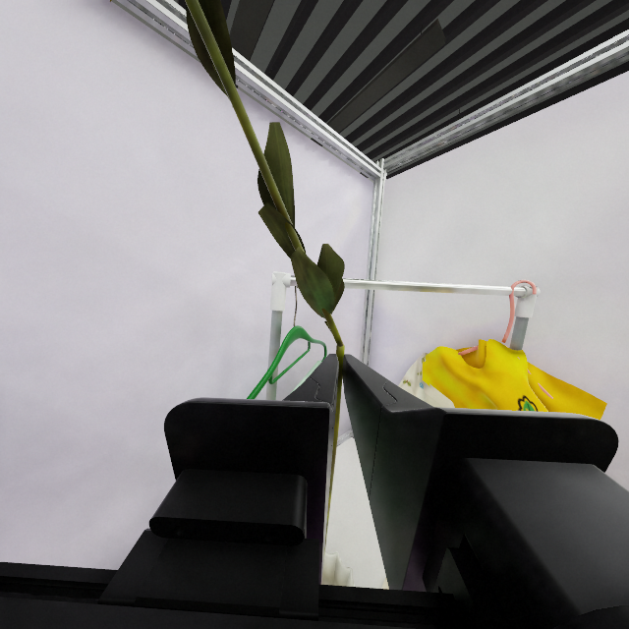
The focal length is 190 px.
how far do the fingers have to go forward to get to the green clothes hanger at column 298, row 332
About 8.1 inches.
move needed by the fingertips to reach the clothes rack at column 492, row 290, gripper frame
11.8 inches right, 0.2 inches up, 10.3 inches forward.
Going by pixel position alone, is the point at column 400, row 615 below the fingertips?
Yes.
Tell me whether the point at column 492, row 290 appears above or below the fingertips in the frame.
Above.
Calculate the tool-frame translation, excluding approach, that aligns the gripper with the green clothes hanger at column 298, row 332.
1.9 inches left, 2.4 inches down.
